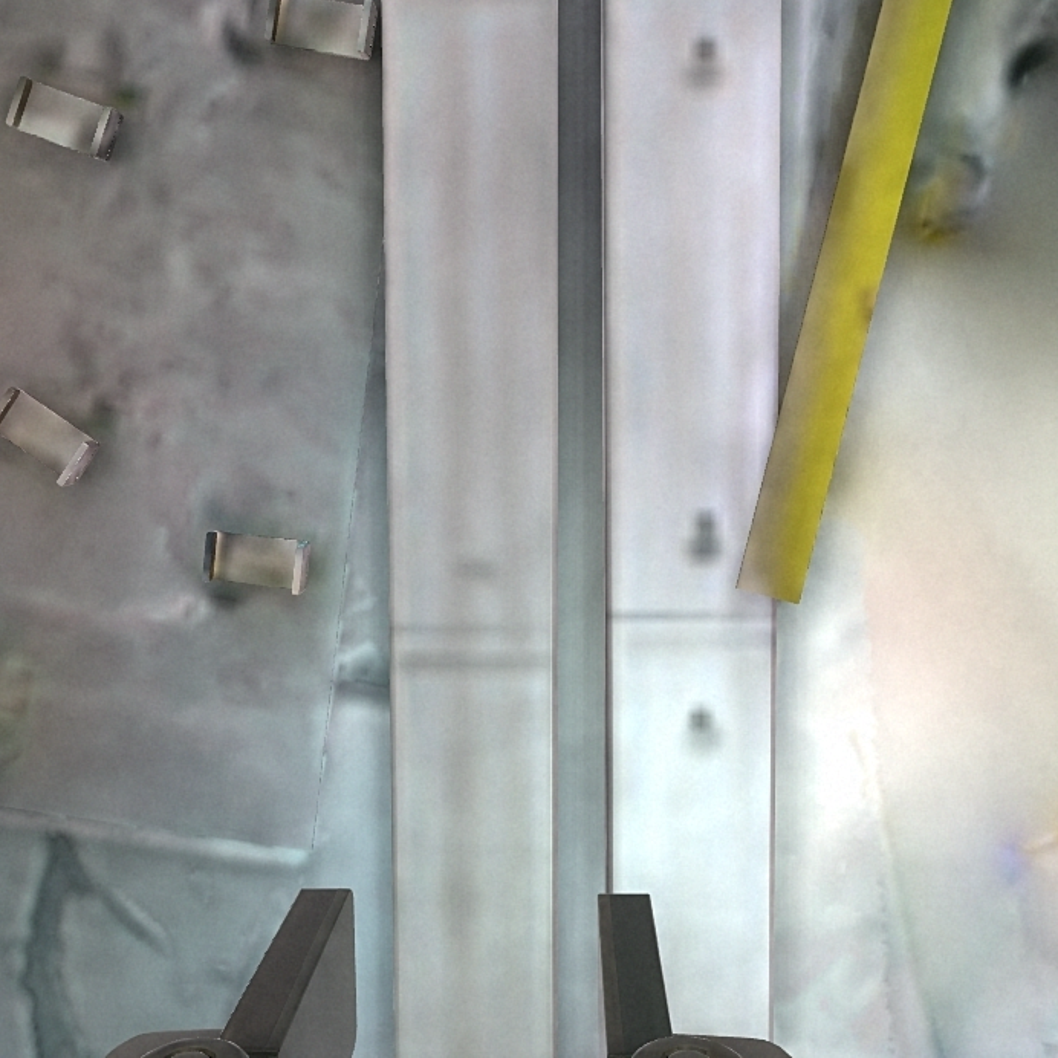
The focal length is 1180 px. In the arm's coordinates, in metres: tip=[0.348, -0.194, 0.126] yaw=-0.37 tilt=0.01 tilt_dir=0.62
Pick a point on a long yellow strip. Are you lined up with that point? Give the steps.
Long yellow strip: at (867, 153)
Where the gripper would land: (492, 865)
Gap right in the image: about 0.057 m
Gap up in the image: about 0.107 m
Image right, in the arm's axes = (cos(yaw), sin(yaw)) = (cos(-0.37), sin(-0.37)) = (0.932, -0.362)
Image up, in the arm's axes = (-sin(yaw), cos(yaw)) = (0.362, 0.932)
Move = gap right * image right + gap up * image up = 0.057 * (0.932, -0.362) + 0.107 * (0.362, 0.932) = (0.092, 0.079) m
New position = tip + move = (0.348, -0.194) + (0.092, 0.079) = (0.440, -0.115) m
Length of the move = sqrt(0.092^2 + 0.079^2) = 0.121 m
Lined up (within 0.02 m)? 0.121 >= 0.02, so no
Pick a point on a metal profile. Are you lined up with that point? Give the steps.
Metal profile: at (456, 974)
Where the gripper would land: (492, 865)
Gap right in the image: about -0.006 m
Gap up in the image: about -0.018 m
Image right, in the arm's axes = (cos(yaw), sin(yaw)) = (cos(-0.37), sin(-0.37)) = (0.932, -0.362)
Image up, in the arm's axes = (-sin(yaw), cos(yaw)) = (0.362, 0.932)
Move = gap right * image right + gap up * image up = -0.006 * (0.932, -0.362) + (-0.018) * (0.362, 0.932) = (-0.012, -0.015) m
New position = tip + move = (0.348, -0.194) + (-0.012, -0.015) = (0.336, -0.209) m
Length of the move = sqrt((-0.012)^2 + (-0.015)^2) = 0.019 m
Lined up (within 0.02 m)? 0.019 < 0.02, so yes
